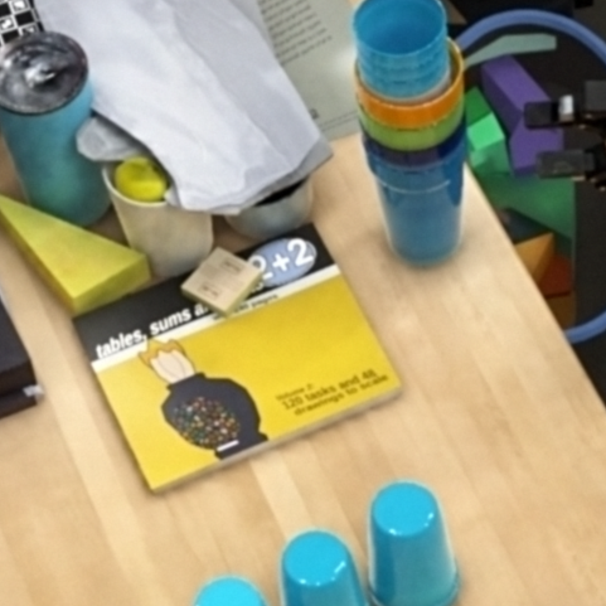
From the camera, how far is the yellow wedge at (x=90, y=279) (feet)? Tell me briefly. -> Maybe 8.4 ft.
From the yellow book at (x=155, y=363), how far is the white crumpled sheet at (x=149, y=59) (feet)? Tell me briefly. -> 0.9 ft
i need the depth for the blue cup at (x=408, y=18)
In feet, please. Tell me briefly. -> About 7.9 ft from the camera.
